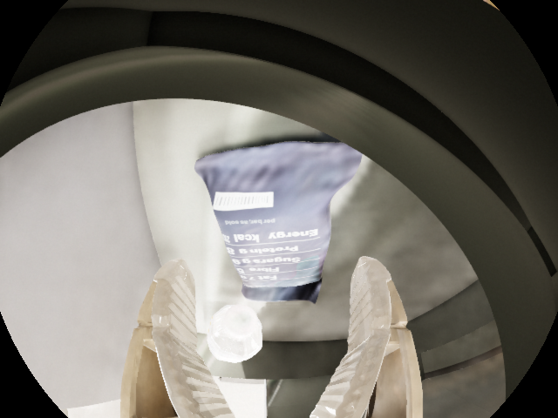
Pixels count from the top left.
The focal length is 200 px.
What's the distance to the dark blue snack bar packet at x=262, y=235 from the camera position? Answer in a sentence.
Answer: Its depth is about 97 mm.
Please tell me the depth of pixel x=323, y=192 as seen from the camera. Answer in a sentence.
Answer: I'd estimate 85 mm.
i need the depth for pixel x=423, y=205
Tell me briefly.
Answer: 110 mm or so.
From this vantage point, how far off is pixel x=477, y=285? Tell me briefly.
Answer: Roughly 258 mm.
What's the range from the camera to pixel x=332, y=269? Tell me briefly.
Answer: 159 mm.
